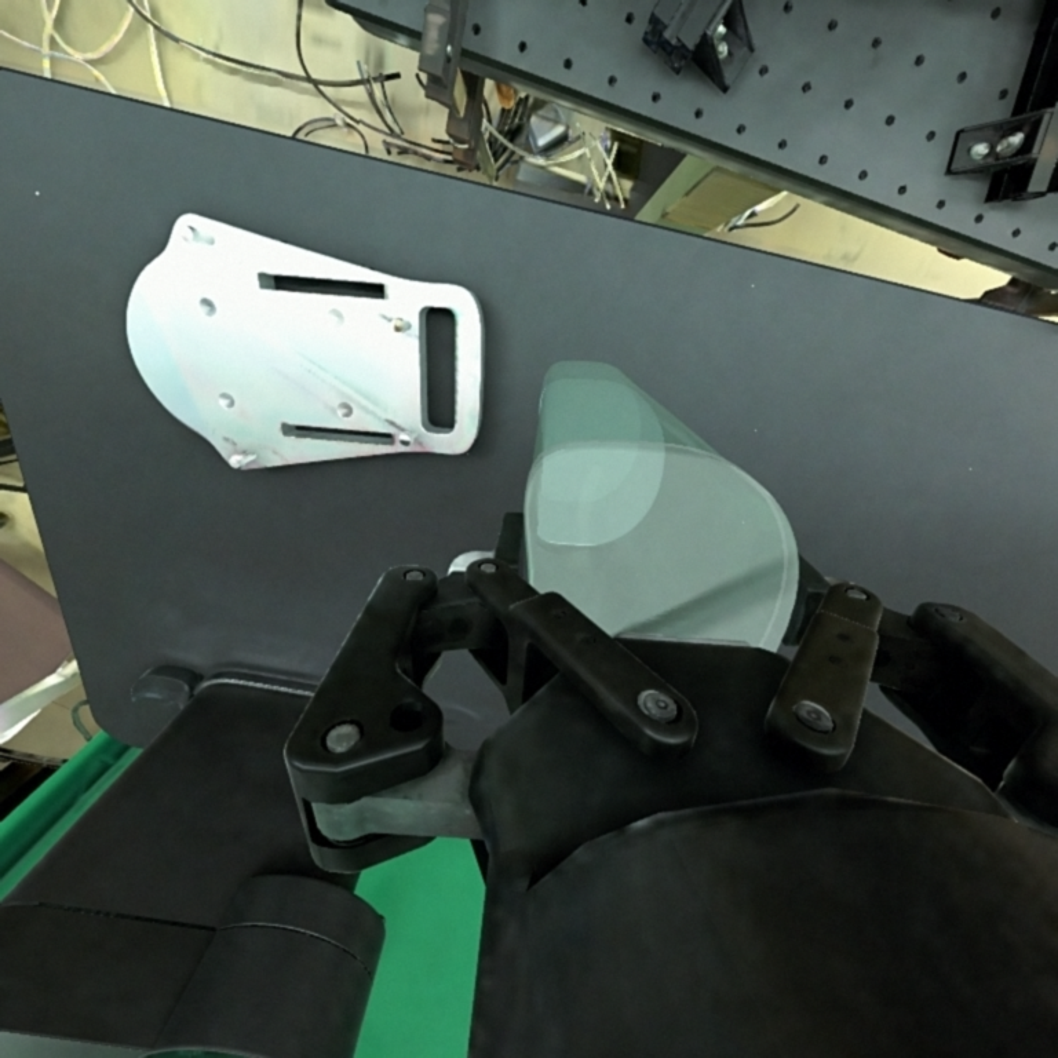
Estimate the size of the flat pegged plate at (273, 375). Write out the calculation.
Actual span: about 28.5 cm
Opposite edges: (126, 317), (482, 413)
Span in pixels = sqrt((482 - 126)^2 + (413 - 317)^2) = 369 px
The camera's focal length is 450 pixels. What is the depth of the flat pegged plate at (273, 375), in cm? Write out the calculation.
Distance = focal length * actual span / span in pixels = 450 * 28.5 / 369 = 34.8 cm
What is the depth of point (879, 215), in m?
0.336
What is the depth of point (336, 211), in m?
0.337
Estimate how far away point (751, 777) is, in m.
0.070
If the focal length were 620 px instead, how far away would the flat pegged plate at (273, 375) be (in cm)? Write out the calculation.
Distance = focal length * actual span / span in pixels = 620 * 28.5 / 369 = 47.9 cm
